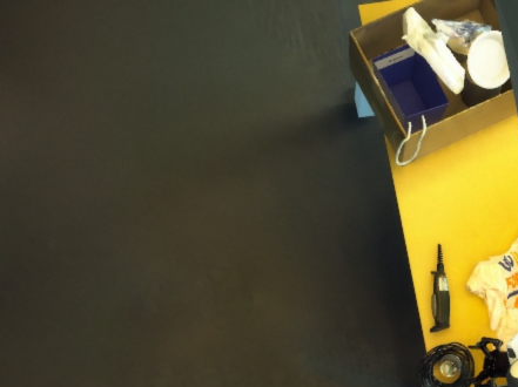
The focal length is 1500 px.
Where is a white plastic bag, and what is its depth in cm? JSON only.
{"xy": [445, 62], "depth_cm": 431.4}
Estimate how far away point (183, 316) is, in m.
5.180
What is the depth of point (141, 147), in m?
5.315
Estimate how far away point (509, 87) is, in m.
4.642
